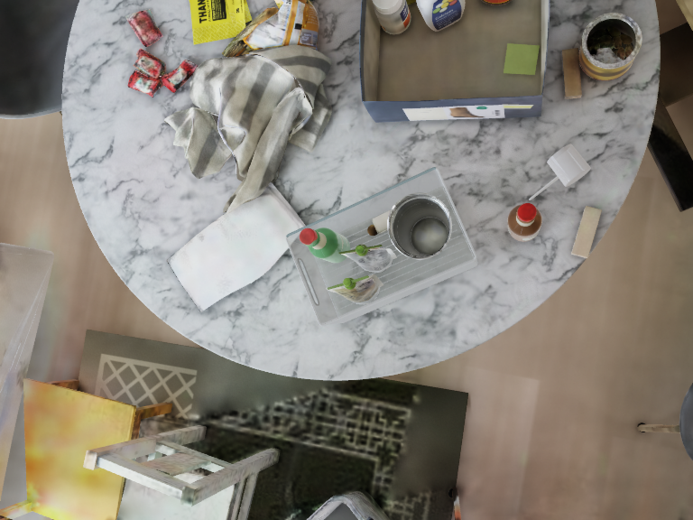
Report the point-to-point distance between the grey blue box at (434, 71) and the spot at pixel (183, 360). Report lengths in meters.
1.21 metres
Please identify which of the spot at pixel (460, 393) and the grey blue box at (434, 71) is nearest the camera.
The grey blue box at (434, 71)
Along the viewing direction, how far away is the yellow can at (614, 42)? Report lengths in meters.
1.11 metres
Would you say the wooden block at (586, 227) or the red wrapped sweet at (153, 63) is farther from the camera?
The red wrapped sweet
